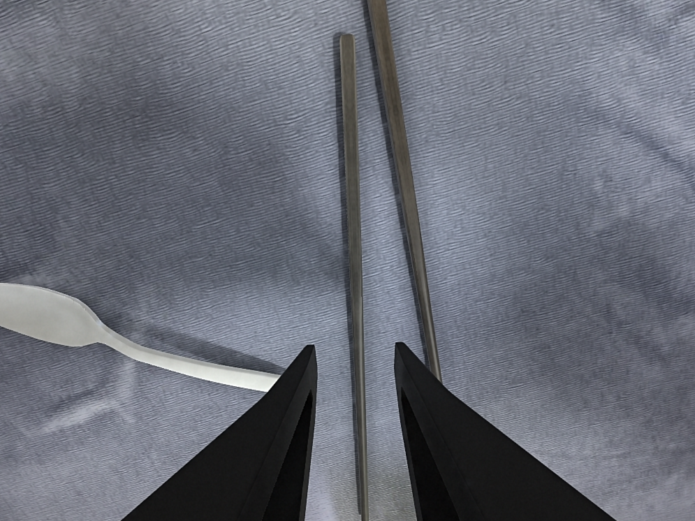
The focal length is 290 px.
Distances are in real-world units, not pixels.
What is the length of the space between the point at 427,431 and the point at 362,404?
9.2 centimetres

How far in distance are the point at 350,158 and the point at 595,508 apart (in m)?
0.118

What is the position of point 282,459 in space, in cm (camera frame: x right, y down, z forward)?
(-1.4, 4.2, 6.1)

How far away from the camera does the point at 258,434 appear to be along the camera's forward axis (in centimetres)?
5.7

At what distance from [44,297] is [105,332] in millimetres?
34

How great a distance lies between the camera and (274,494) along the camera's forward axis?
7.8 cm

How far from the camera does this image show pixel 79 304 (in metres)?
0.132

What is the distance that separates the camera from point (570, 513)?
3.9 centimetres

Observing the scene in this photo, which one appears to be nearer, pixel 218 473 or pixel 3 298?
pixel 218 473

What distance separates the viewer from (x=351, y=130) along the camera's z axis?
12.0 cm

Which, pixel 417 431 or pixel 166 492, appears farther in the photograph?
pixel 417 431

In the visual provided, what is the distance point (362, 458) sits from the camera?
0.514 feet

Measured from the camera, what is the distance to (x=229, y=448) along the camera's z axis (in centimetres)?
5.4

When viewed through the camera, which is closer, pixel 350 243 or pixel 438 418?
pixel 438 418

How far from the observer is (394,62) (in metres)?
0.115

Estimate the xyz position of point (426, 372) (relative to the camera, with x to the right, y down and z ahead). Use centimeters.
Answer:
(2.2, 3.1, 7.9)

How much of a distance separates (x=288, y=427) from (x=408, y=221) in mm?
93
